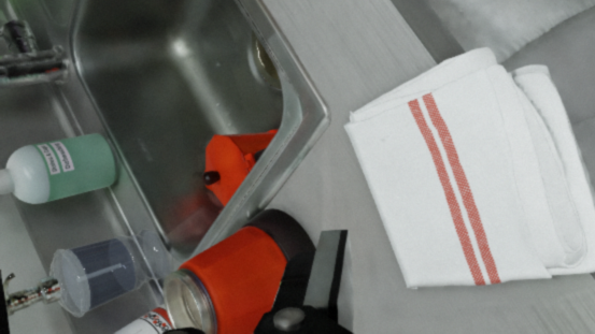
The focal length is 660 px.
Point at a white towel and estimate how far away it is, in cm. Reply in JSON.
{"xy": [516, 162], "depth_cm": 42.7}
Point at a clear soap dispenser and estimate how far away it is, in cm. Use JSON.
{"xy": [112, 259], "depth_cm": 80.3}
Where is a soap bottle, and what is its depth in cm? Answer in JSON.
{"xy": [52, 172], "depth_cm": 83.7}
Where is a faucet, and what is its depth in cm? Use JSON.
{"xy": [15, 67], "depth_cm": 90.4}
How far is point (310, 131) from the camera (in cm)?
57.5
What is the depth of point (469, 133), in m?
0.45
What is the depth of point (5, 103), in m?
1.01
